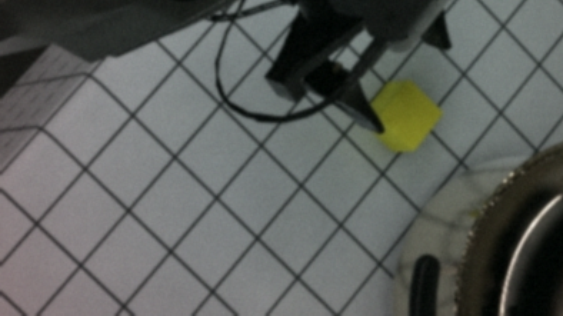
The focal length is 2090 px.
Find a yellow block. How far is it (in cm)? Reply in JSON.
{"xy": [402, 109], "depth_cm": 138.0}
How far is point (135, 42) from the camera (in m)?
0.932
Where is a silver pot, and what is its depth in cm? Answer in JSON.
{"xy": [429, 235], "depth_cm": 137.0}
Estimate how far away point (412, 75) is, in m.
1.423
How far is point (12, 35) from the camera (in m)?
0.911
